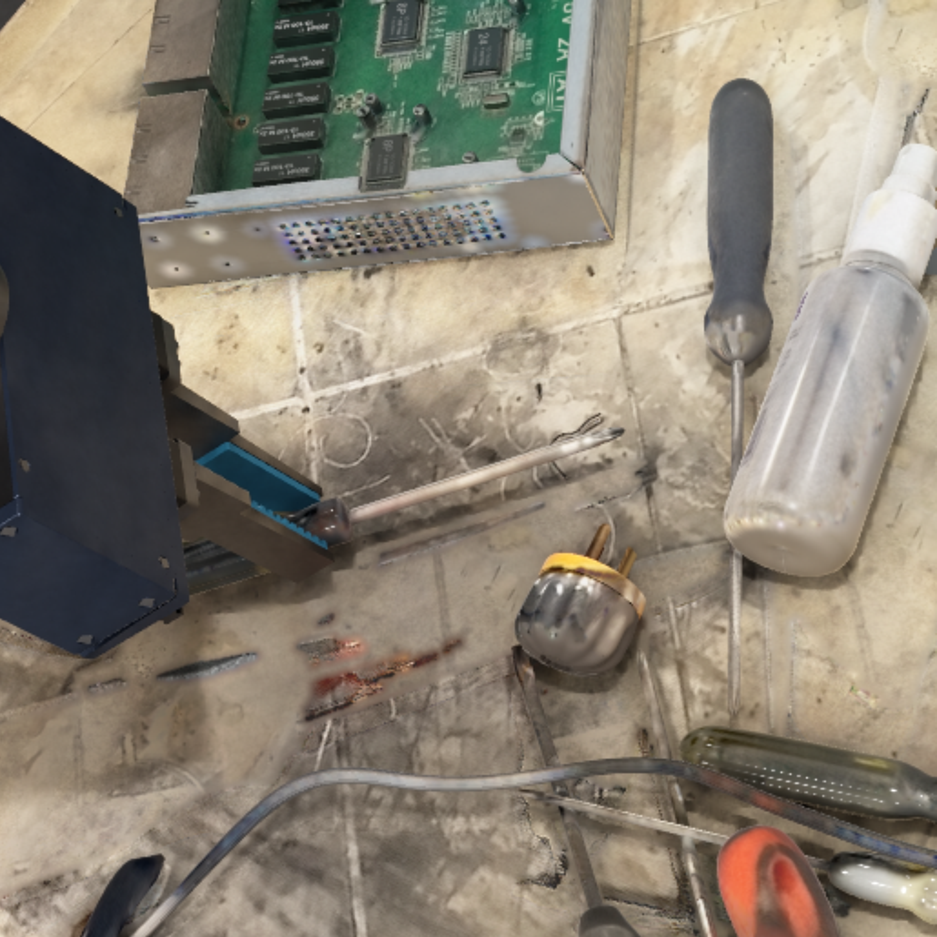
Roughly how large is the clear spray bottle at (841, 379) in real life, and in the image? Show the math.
True size ~ 10.7 cm
Edge pixels: (775, 571), (881, 263)
Size in the image = sqrt((881 - 775)**2 + (571 - 263)**2) = 326 px
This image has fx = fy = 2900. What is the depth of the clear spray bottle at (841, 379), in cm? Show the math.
Distance = focal length * true size / size in the image = 2900 * 10.7 / 326 = 95.2 cm
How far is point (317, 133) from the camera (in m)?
1.088
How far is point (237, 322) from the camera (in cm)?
107.6
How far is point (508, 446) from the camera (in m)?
1.008
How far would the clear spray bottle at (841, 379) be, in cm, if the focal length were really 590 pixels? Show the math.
Distance = focal length * true size / size in the image = 590 * 10.7 / 326 = 19.4 cm
